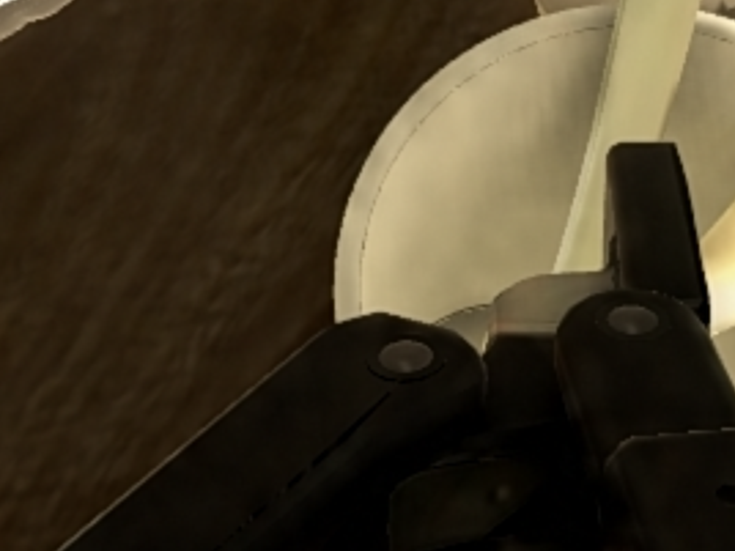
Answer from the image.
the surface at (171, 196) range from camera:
33.4 centimetres.
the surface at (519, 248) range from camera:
30.0 centimetres.
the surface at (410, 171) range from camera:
23.2 centimetres.
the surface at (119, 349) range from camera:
32.3 centimetres.
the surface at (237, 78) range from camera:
34.4 centimetres.
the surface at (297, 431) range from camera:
11.6 centimetres.
